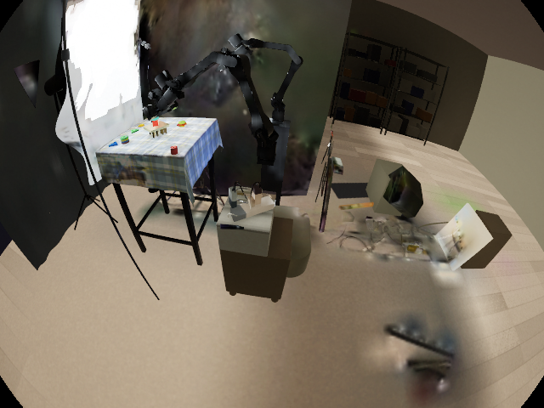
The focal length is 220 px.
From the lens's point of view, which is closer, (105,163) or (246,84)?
(246,84)

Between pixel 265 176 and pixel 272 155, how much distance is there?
1.920 ft

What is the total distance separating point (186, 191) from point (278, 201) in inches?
27.99

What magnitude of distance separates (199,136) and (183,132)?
11.9 cm

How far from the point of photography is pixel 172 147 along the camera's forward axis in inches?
32.22

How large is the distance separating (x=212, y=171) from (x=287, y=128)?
0.553 meters

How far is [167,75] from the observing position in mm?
708

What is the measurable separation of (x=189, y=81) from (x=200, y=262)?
1.035m

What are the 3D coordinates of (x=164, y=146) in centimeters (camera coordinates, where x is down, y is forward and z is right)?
(-25.5, 88.5, -47.9)

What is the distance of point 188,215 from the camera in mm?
1060

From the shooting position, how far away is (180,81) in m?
0.691

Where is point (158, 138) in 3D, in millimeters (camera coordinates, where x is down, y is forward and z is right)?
(-317, 951, -553)

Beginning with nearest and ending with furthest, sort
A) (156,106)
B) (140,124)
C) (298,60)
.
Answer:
(156,106)
(298,60)
(140,124)

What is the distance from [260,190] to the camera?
84.9cm

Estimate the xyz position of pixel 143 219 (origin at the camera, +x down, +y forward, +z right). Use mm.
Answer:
(106, 1314, -864)

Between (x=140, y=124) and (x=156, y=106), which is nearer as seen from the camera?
(x=156, y=106)

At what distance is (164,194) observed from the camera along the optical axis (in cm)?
155.0

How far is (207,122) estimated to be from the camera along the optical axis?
1.140m

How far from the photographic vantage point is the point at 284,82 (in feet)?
3.456

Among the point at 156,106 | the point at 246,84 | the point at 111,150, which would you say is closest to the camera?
the point at 246,84

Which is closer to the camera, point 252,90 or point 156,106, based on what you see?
point 252,90

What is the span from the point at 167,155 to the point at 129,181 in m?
0.289

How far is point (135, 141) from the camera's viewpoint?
0.927m
